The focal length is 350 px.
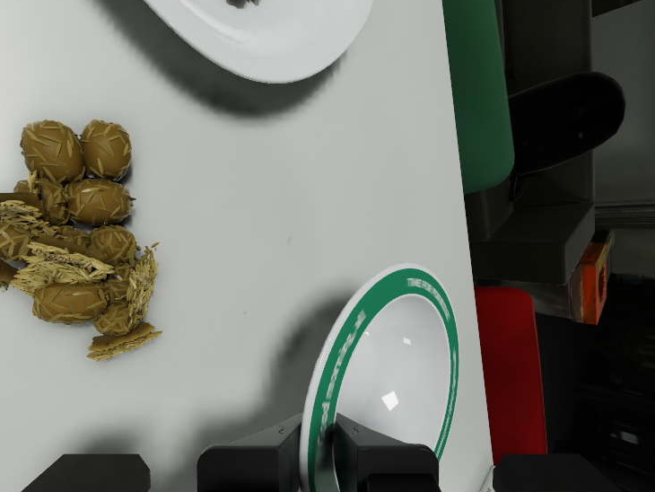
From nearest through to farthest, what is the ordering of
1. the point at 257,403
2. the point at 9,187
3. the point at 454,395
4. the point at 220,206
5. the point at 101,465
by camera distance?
the point at 101,465 < the point at 9,187 < the point at 220,206 < the point at 257,403 < the point at 454,395

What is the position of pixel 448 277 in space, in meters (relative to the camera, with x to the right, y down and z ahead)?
(0.152, 0.041, 0.441)

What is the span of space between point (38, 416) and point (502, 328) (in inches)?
27.72

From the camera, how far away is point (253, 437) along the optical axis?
135 mm

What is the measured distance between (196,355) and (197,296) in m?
0.035

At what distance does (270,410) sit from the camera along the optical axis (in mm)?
245

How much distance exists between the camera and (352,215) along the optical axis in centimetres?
30.4

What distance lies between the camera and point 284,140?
24.9 cm

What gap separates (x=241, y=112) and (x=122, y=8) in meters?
0.077

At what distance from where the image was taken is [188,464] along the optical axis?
0.203 metres

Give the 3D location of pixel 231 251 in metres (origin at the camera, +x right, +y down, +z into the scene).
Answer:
(-0.062, 0.004, 0.220)

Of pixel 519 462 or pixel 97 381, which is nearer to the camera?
pixel 519 462

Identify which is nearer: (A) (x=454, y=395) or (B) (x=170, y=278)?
(B) (x=170, y=278)

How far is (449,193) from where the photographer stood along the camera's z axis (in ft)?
1.435

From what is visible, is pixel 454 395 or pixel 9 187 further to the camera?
pixel 454 395

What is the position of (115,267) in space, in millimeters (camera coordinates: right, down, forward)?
(-101, 11, 162)

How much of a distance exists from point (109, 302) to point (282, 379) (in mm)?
134

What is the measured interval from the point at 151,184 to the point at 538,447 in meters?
0.893

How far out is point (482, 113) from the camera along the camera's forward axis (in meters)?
0.532

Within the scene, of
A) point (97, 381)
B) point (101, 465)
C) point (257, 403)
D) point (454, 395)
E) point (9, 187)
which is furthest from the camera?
point (454, 395)

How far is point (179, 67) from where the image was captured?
0.194 metres

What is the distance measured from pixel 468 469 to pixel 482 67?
1.914ft

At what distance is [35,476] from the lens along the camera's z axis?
0.152m
